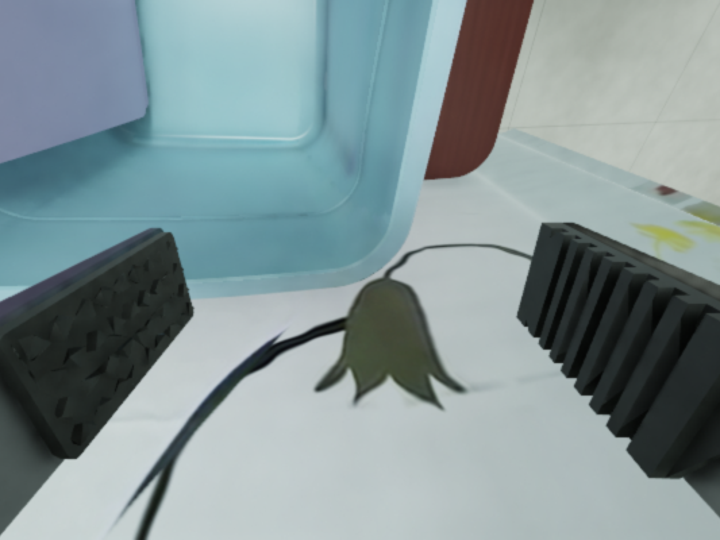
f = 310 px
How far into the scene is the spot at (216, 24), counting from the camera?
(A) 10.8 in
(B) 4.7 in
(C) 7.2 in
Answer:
A
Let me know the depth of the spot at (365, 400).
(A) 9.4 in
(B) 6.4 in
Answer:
B
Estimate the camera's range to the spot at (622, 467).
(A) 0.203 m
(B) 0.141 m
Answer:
B
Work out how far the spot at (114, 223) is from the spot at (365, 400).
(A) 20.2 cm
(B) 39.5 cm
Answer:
A
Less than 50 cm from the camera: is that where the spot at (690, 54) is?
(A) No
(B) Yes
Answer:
A
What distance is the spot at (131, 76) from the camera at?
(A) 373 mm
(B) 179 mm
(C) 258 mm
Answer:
C
